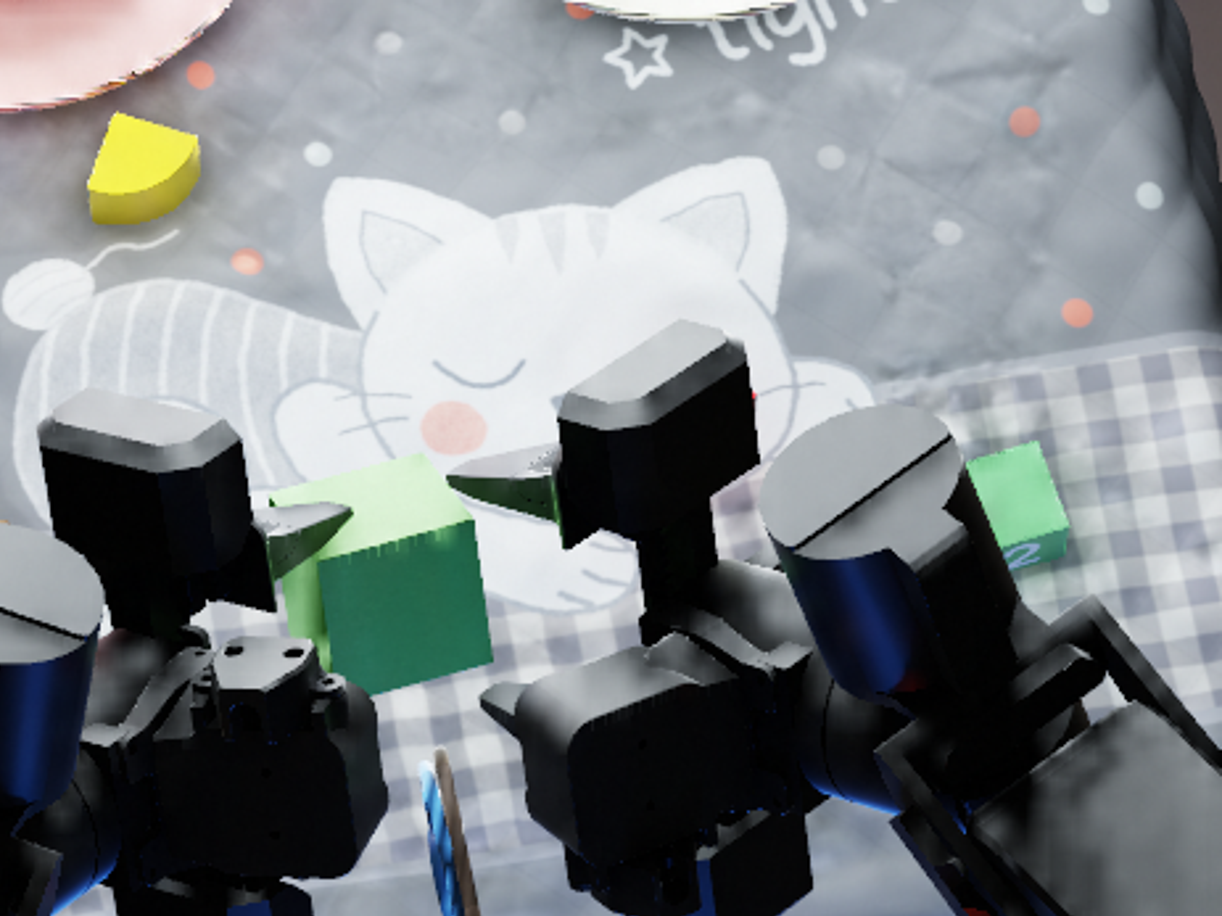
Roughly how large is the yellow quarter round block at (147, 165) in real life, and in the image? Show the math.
Real span: about 3.5 cm
Endpoints: (130, 223), (159, 127)
Apparent span = sqrt((159 - 130)^2 + (223 - 127)^2) = 100 px
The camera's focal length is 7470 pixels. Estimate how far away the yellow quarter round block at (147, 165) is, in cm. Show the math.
Distance from the camera = focal length * real span / apparent span = 7470 * 3.5 / 100 = 261.4 cm
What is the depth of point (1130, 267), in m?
2.417
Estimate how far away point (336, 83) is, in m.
2.456
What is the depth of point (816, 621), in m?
2.043
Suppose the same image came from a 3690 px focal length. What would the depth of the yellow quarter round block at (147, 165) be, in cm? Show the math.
Distance from the camera = focal length * real span / apparent span = 3690 * 3.5 / 100 = 129.2 cm
